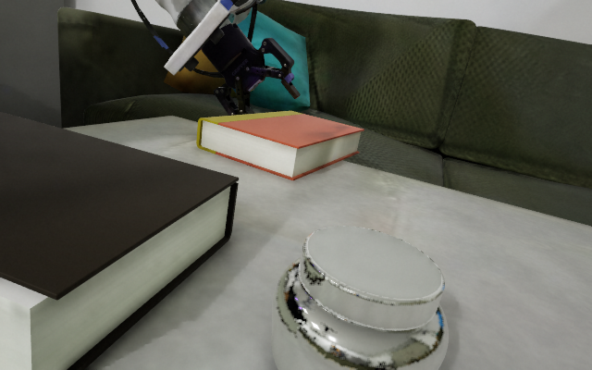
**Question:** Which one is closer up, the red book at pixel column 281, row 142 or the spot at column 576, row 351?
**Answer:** spot at column 576, row 351

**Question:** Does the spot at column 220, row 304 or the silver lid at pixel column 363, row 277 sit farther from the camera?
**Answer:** spot at column 220, row 304

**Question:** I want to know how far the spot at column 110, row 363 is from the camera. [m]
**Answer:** 0.159

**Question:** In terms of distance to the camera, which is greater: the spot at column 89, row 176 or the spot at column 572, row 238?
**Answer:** spot at column 572, row 238

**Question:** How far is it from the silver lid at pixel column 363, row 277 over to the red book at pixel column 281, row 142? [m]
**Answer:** 0.300

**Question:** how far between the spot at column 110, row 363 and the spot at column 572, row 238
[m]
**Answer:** 0.473

